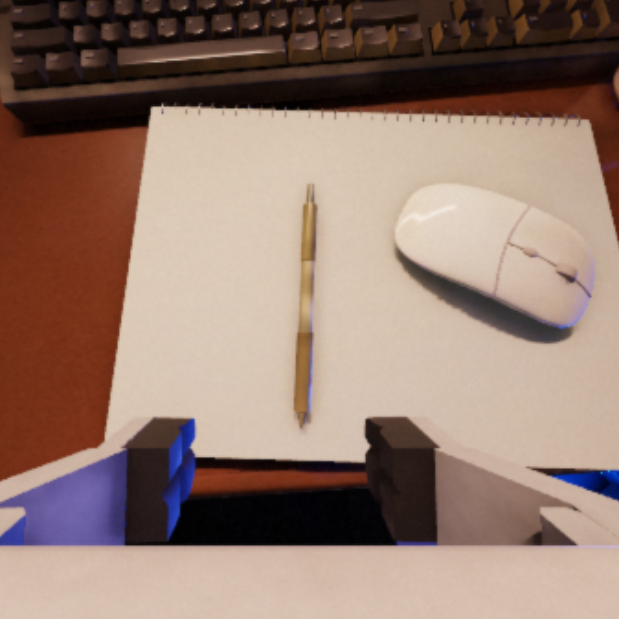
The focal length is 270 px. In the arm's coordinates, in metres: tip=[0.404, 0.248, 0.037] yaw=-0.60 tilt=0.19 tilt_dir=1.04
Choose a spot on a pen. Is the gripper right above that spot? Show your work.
Pen: pixel (302, 368)
Going straight down, the gripper lands at: (280, 394)
Gap right in the picture ~ 0.011 m
Gap up in the picture ~ 0.015 m
Picture right, in the arm's axes = (cos(yaw), sin(yaw)) = (cos(-0.60), sin(-0.60)) = (0.825, -0.565)
Picture up, in the arm's axes = (-sin(yaw), cos(yaw)) = (0.565, 0.825)
Move = gap right * picture right + gap up * picture up = 0.011 * (0.825, -0.565) + 0.015 * (0.565, 0.825) = (0.018, 0.006) m
New position = tip + move = (0.404, 0.248) + (0.018, 0.006) = (0.422, 0.254) m
Length of the move = sqrt(0.018**2 + 0.006**2) = 0.019 m
Lined up (within 0.02 m)? 0.019 < 0.02, so yes
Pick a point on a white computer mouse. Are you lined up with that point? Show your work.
White computer mouse: pixel (450, 247)
Going straight down, the gripper lands at: (280, 394)
Gap right in the picture ~ 0.095 m
Gap up in the picture ~ 0.079 m
Picture right, in the arm's axes = (cos(yaw), sin(yaw)) = (cos(-0.60), sin(-0.60)) = (0.825, -0.565)
Picture up, in the arm's axes = (-sin(yaw), cos(yaw)) = (0.565, 0.825)
Move = gap right * picture right + gap up * picture up = 0.095 * (0.825, -0.565) + 0.079 * (0.565, 0.825) = (0.123, 0.012) m
New position = tip + move = (0.404, 0.248) + (0.123, 0.012) = (0.527, 0.260) m
Length of the move = sqrt(0.123**2 + 0.012**2) = 0.124 m
Lined up (within 0.02 m)? 0.124 >= 0.02, so no
